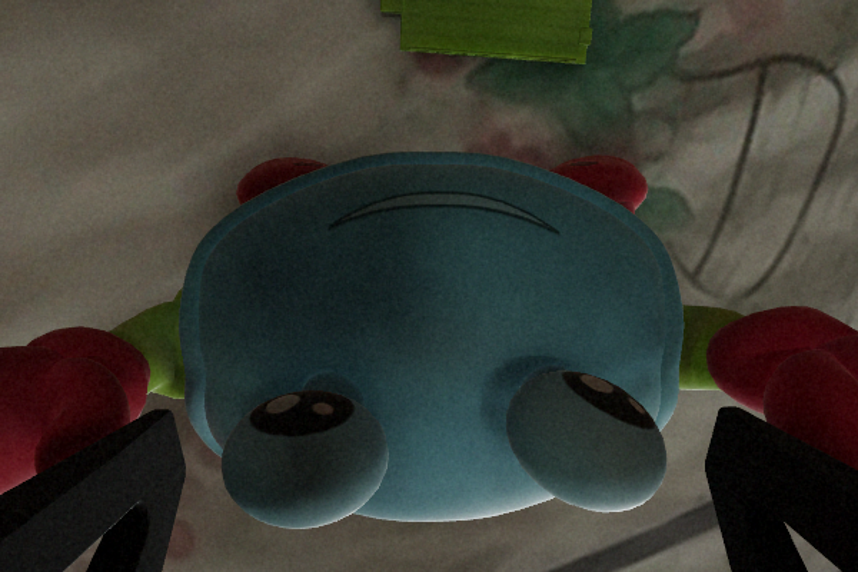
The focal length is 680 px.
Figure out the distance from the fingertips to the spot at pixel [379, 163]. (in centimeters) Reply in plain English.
Roughly 7.2 centimetres.
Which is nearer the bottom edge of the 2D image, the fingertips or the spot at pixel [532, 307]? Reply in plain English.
The fingertips are closer to the bottom edge than the spot at pixel [532, 307].
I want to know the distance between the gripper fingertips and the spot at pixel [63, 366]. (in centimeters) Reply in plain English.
The fingertips are 6.8 centimetres from the spot at pixel [63, 366].
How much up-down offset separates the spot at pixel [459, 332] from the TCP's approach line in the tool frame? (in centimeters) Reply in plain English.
A correction of 0.9 centimetres up.
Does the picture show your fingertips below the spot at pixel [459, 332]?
Yes.
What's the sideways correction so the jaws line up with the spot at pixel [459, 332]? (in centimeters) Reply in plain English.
0.2 centimetres to the right, approximately.
